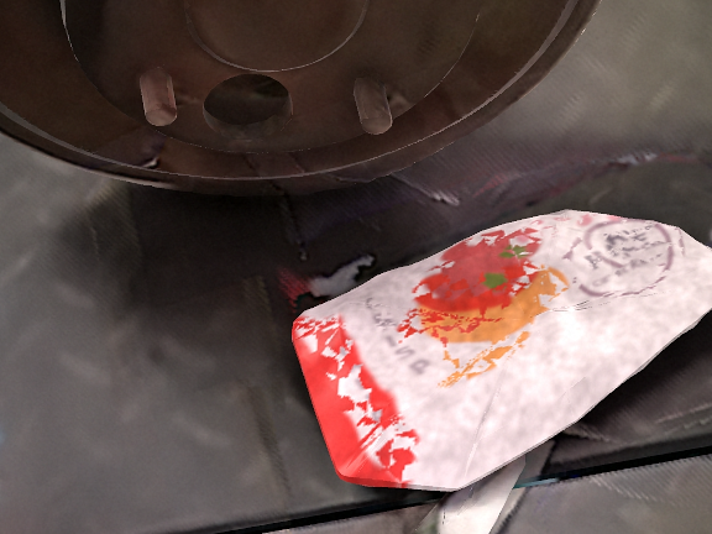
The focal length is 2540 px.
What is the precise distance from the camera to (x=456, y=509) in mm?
886

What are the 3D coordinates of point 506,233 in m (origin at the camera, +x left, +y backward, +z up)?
(-0.057, -0.965, 0.013)

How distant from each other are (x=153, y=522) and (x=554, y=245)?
0.608ft

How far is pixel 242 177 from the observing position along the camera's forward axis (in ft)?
3.189

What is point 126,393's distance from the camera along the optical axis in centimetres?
93.7

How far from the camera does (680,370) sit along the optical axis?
3.044ft

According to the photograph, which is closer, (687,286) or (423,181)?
(687,286)

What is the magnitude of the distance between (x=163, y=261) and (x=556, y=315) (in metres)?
0.158

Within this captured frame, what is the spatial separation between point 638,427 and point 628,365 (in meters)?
0.024

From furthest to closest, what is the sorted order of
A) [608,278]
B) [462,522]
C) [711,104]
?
[711,104] > [608,278] > [462,522]

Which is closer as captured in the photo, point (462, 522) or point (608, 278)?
point (462, 522)

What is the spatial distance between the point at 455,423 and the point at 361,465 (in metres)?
0.037

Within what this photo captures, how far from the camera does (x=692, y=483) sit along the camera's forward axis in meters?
0.892

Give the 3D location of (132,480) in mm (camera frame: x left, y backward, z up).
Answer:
(80, -911, -76)

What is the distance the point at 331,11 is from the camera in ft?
2.854

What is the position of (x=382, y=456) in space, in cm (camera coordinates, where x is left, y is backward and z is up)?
(-0.9, -88.4, -6.6)

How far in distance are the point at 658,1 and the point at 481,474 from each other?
0.866 feet

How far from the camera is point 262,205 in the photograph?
99.4 cm

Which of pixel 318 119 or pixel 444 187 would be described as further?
pixel 444 187

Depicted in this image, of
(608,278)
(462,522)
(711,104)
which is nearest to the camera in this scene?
(462,522)

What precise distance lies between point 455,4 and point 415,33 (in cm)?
1.8

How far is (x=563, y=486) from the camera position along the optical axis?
89.5 centimetres

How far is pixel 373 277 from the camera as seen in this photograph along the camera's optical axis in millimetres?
949
